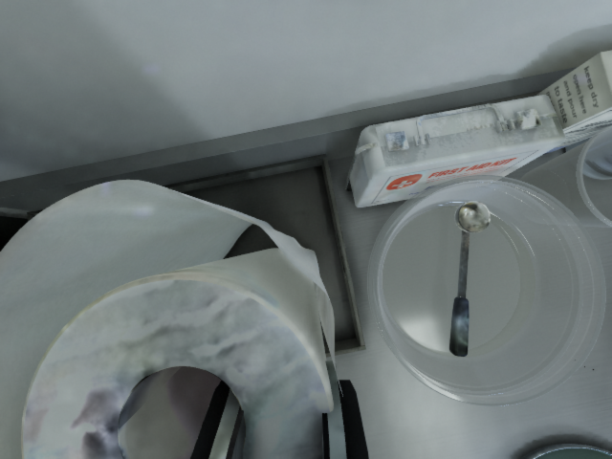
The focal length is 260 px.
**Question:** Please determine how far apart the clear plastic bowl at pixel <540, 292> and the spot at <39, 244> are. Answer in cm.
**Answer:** Around 49.3 cm

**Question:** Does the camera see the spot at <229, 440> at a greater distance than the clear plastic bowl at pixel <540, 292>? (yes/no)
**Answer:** No

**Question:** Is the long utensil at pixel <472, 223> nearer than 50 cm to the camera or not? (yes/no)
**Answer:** Yes

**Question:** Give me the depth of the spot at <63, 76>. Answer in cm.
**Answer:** Around 17.1 cm

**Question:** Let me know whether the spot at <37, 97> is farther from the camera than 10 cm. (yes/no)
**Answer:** Yes

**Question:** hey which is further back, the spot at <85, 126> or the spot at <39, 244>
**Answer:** The spot at <85, 126>

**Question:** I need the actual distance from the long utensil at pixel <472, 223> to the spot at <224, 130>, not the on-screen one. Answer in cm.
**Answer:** Around 33.6 cm

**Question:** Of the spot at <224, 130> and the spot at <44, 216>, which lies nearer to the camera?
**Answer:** The spot at <44, 216>

